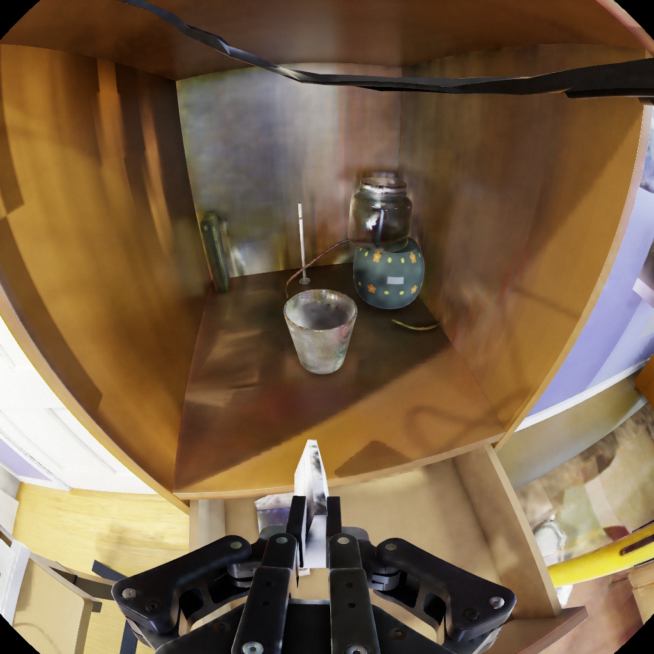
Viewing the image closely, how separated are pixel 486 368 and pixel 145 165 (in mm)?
424

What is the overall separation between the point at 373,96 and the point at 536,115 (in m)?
0.289

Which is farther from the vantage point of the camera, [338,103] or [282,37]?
[338,103]

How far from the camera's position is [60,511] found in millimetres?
960

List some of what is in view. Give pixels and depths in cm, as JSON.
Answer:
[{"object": "rounded floral container", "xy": [391, 291], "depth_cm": 38.5}, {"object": "cup", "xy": [331, 317], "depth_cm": 34.7}, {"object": "barrier post", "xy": [557, 575], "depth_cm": 35.9}, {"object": "long thin box", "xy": [218, 254], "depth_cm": 43.6}, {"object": "jar", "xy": [375, 230], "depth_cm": 34.7}]

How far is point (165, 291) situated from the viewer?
29.4cm

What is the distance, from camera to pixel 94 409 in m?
0.146

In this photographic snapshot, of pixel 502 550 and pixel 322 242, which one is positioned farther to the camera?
pixel 322 242

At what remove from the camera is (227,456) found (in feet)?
0.843

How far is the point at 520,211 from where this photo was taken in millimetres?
210

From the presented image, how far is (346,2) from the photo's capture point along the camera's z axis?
0.114 m

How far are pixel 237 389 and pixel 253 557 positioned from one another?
242 mm

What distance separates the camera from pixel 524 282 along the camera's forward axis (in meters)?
0.223

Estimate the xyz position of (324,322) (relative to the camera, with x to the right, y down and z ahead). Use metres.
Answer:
(-0.003, -0.005, 0.354)

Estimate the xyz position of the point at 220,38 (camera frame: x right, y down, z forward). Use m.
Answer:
(-0.043, -0.116, 0.075)

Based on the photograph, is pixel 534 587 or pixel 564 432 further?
pixel 564 432

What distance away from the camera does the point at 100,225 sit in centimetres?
16.8

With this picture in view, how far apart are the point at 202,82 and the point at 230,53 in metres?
0.355
